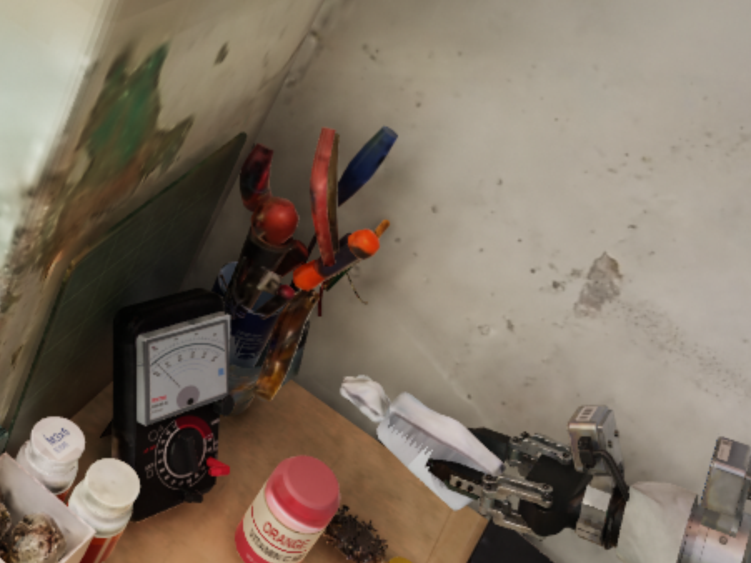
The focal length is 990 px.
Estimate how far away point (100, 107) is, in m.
0.59
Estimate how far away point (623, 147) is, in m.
0.84
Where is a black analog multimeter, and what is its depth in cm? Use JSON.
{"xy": [162, 370], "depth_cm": 80.8}
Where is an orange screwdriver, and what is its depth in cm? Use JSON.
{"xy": [310, 277], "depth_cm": 86.5}
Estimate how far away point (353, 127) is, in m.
0.94
